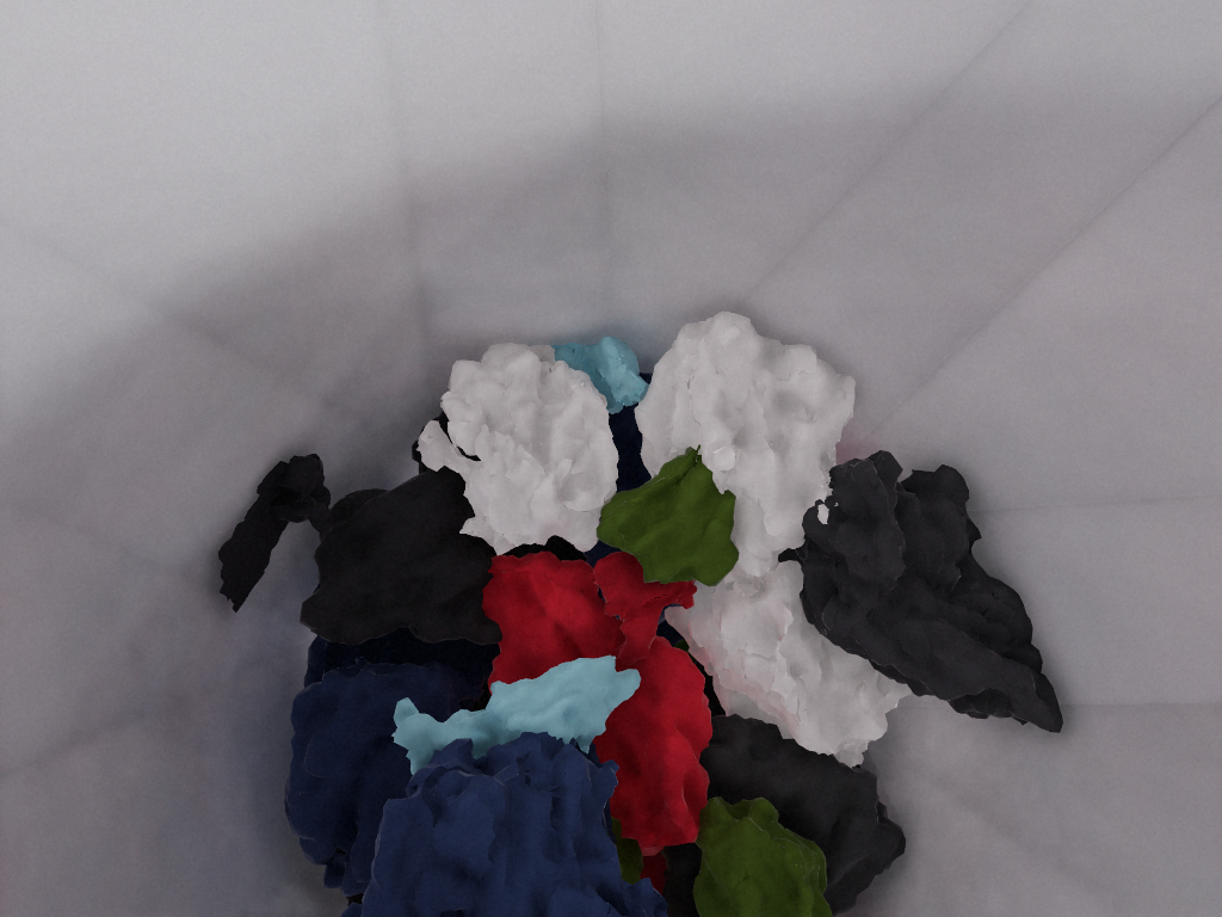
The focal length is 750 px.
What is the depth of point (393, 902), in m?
0.11
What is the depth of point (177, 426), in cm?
12.5
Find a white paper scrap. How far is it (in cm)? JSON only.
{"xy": [523, 438], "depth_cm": 16.6}
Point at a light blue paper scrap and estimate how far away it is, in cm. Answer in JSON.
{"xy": [560, 696], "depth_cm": 13.6}
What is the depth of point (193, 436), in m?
0.13
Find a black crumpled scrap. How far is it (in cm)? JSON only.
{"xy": [878, 586], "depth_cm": 15.0}
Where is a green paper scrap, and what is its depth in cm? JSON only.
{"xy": [672, 542], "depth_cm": 15.5}
